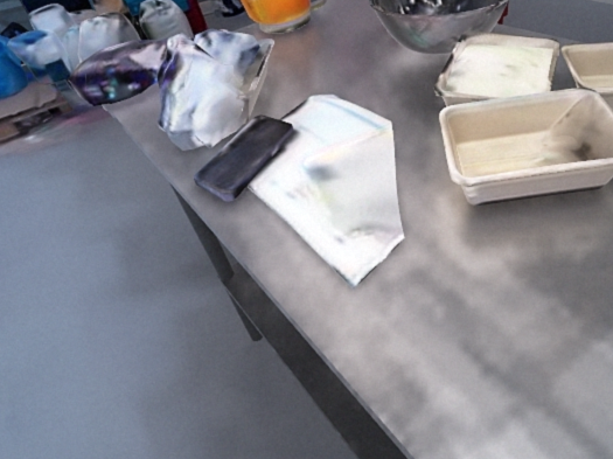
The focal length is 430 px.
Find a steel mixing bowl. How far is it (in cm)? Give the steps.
Pixel: (419, 21)
Edges: (377, 14), (502, 14)
Apparent span = 502 - 377 = 125 px
True span ≈ 19.3 cm
Depth = focal length × true span / apparent span = 430 × 19.3 / 125 = 66.4 cm
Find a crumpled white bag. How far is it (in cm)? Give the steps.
Pixel: (199, 115)
Edges: (157, 79), (236, 96)
Apparent span = √((236 - 157)² + (96 - 79)²) = 81 px
True span ≈ 10.4 cm
Depth = focal length × true span / apparent span = 430 × 10.4 / 81 = 55.2 cm
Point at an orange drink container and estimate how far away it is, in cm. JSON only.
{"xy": [279, 14], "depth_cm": 85.8}
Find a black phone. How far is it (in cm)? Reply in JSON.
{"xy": [237, 175], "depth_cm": 49.6}
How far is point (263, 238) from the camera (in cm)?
43.1
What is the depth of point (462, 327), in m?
0.331
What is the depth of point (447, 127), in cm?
45.0
